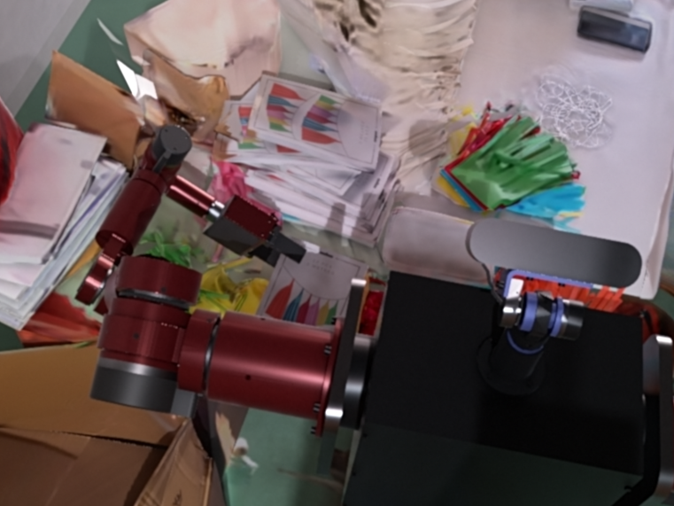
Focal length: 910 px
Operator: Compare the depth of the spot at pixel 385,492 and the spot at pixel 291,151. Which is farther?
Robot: the spot at pixel 291,151
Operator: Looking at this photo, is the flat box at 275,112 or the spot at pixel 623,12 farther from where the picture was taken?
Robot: the spot at pixel 623,12
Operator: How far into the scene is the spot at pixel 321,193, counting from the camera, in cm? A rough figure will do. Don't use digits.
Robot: one hundred sixty-eight centimetres
